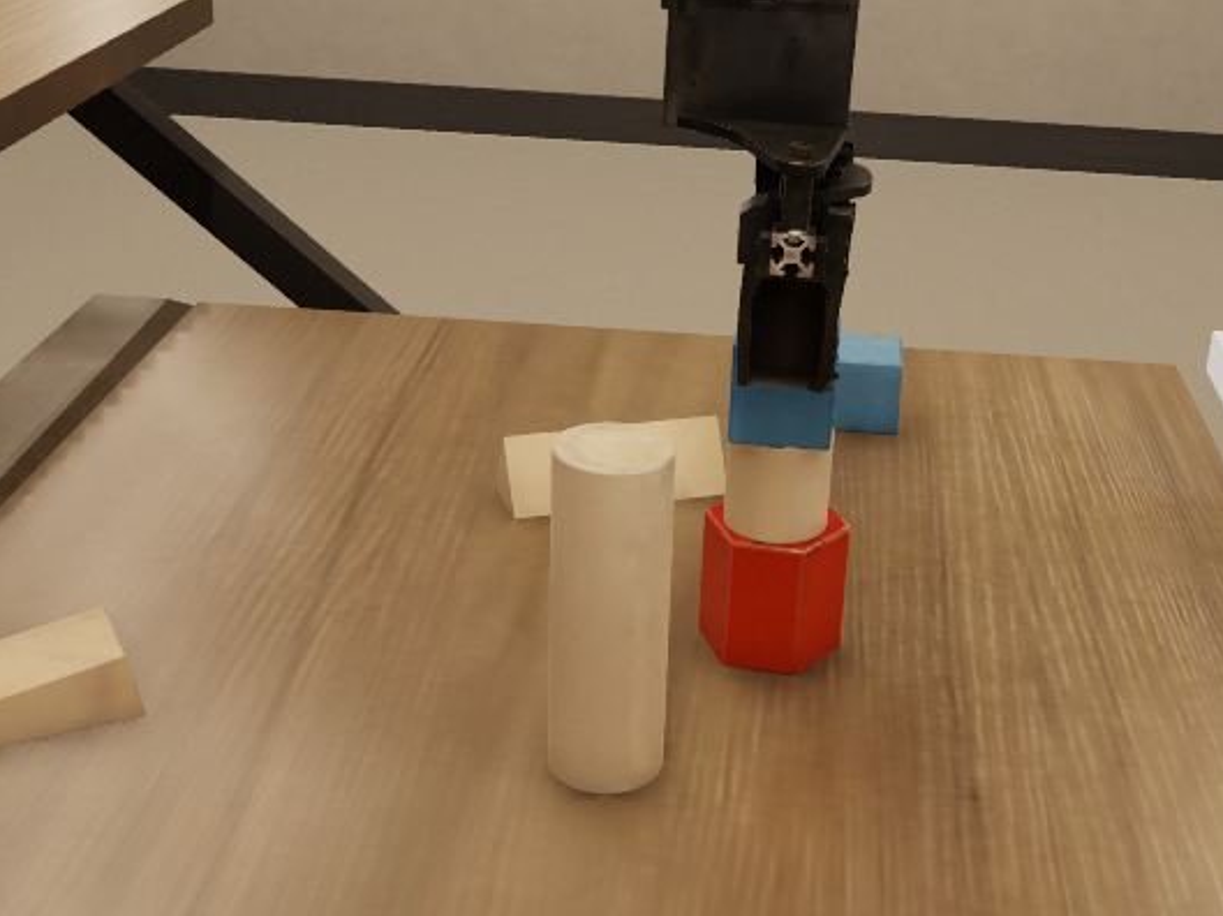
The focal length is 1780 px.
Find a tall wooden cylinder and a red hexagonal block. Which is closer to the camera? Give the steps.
Tall wooden cylinder: pixel (611, 496), depth ≈ 41.3 cm
Red hexagonal block: pixel (789, 586), depth ≈ 49.3 cm
Comparison: 41.3 < 49.3
Closer: tall wooden cylinder
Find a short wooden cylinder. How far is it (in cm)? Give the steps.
Pixel: (754, 473)
Opposite edges: (726, 485), (829, 485)
Apparent span = 829 - 726 = 103 px
Physical span ≈ 2.8 cm
Depth = focal length × physical span / apparent span = 1780 × 2.8 / 103 = 48.4 cm
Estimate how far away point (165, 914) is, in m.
0.40
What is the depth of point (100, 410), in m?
0.65
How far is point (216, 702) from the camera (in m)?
0.48
